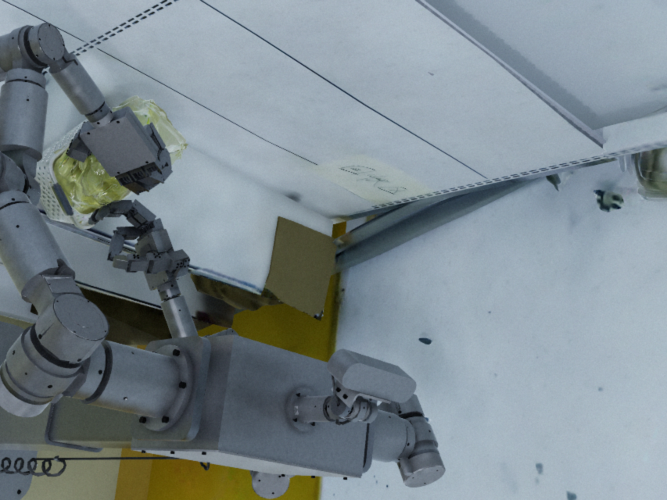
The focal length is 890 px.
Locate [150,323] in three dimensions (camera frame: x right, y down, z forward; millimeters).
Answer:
(-551, 220, 2681)

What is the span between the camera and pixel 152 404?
1.29 meters

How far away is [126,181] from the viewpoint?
1.61m

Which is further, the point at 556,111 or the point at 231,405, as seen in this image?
the point at 556,111

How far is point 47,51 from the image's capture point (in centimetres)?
140.8

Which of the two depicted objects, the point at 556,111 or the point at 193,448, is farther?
the point at 556,111

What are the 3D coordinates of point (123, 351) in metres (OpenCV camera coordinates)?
(-0.297, 0.144, 1.263)

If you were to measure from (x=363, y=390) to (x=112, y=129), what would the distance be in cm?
62.8

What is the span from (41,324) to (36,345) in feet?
0.10

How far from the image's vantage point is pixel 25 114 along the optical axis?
1.37 m

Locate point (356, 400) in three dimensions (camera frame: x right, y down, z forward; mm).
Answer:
(35, 224, 1324)

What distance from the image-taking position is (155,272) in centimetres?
171.6

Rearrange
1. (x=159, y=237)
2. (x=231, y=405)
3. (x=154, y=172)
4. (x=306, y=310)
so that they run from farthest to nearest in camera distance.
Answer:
(x=306, y=310) → (x=159, y=237) → (x=154, y=172) → (x=231, y=405)

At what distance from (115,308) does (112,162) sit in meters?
1.13

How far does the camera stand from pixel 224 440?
1.29 m

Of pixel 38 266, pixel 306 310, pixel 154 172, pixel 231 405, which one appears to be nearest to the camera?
pixel 38 266

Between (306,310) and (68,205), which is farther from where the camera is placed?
(306,310)

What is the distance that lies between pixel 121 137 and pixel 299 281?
880mm

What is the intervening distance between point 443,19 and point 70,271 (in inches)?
29.51

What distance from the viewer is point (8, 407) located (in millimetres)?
1198

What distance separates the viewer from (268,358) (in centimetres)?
137.8

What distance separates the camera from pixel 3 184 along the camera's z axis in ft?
4.17

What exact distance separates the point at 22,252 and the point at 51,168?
510 mm
